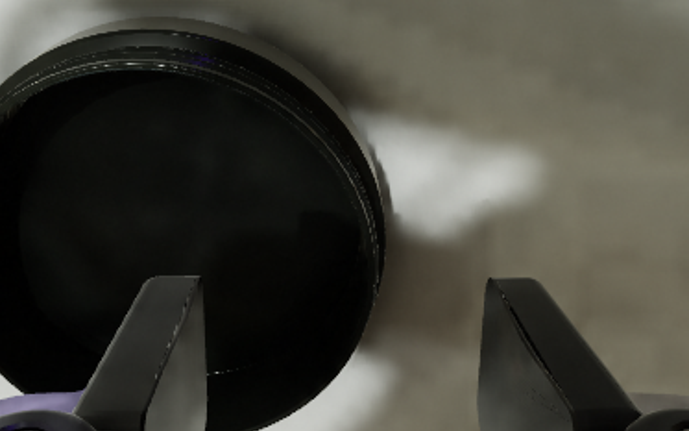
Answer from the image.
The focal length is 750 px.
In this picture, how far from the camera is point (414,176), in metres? 0.18
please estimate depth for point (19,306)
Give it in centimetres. 18
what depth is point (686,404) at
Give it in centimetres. 7
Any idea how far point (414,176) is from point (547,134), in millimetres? 31
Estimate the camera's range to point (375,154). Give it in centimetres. 17
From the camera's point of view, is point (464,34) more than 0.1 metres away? Yes.
